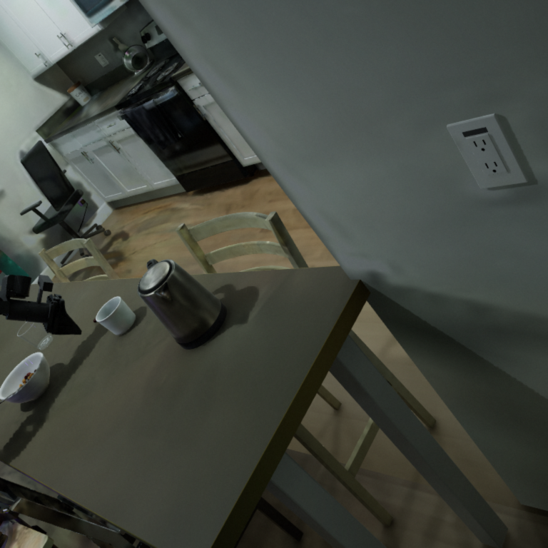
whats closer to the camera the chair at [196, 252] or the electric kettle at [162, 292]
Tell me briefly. The nearer one is the electric kettle.
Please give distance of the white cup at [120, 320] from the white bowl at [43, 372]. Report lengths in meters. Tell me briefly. Estimated: 0.27 meters.
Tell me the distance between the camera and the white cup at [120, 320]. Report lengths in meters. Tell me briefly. 1.68 meters or so.
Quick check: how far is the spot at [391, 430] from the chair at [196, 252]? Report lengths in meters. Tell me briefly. I get 0.86 meters.
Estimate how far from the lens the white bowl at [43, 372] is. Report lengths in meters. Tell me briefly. About 1.73 meters from the camera.
